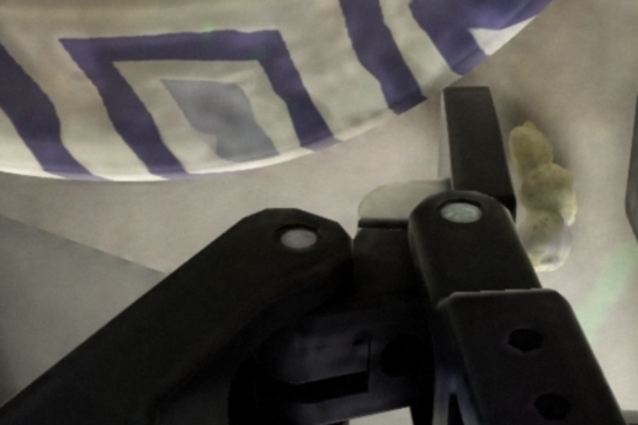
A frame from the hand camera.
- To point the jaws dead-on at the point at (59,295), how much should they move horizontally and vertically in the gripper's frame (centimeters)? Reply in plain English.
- Move the gripper 8 centimetres to the left and 3 centimetres down.
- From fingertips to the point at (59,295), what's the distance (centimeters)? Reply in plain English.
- My estimate: 9 centimetres.
